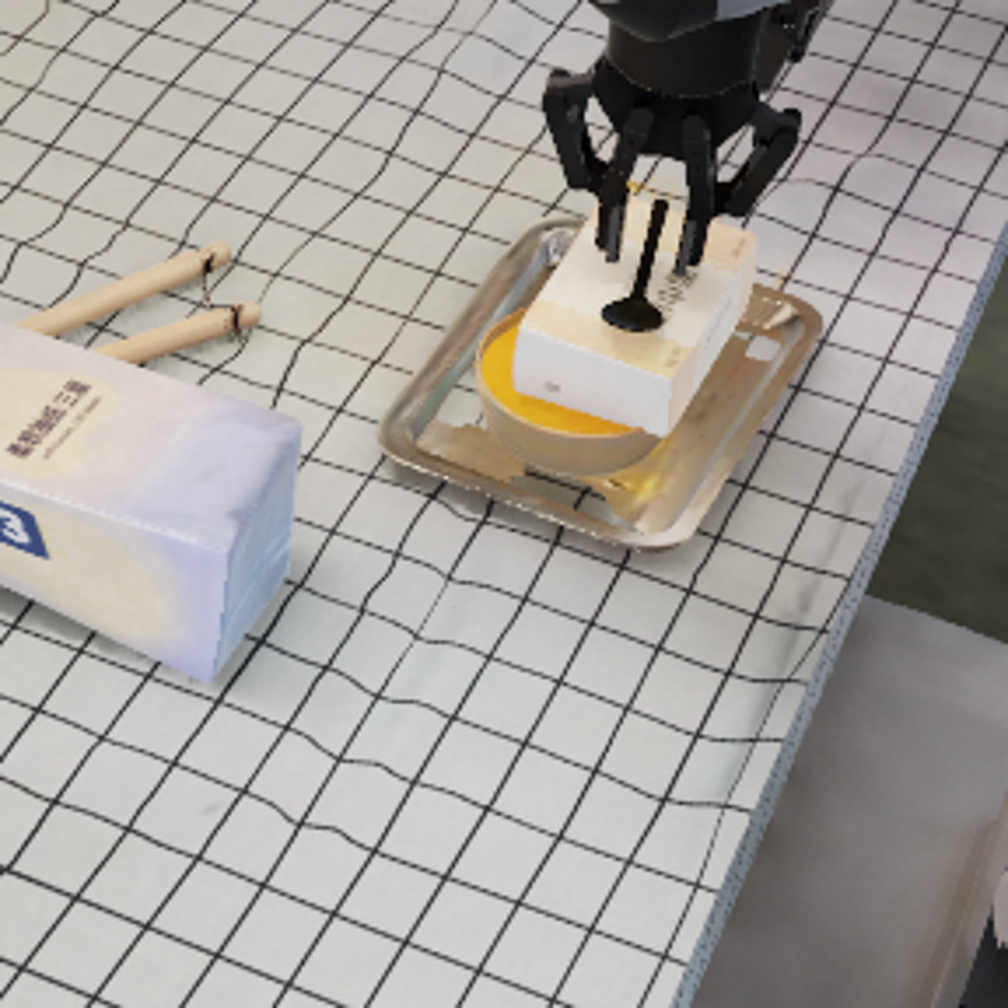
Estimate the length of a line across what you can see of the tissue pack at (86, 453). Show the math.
True span ≈ 13.2 cm
Edge pixels: (21, 593), (129, 364)
Span in pixels = sqrt((129 - 21)^2 + (593 - 364)^2) = 253 px
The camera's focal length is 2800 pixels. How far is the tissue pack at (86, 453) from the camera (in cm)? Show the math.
Distance from the camera = focal length * true span / span in pixels = 2800 * 13.2 / 253 = 146.1 cm
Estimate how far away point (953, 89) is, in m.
1.834
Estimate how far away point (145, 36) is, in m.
1.830
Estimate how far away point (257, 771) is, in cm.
139.1
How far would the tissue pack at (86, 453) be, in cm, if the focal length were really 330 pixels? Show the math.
Distance from the camera = focal length * true span / span in pixels = 330 * 13.2 / 253 = 17.2 cm
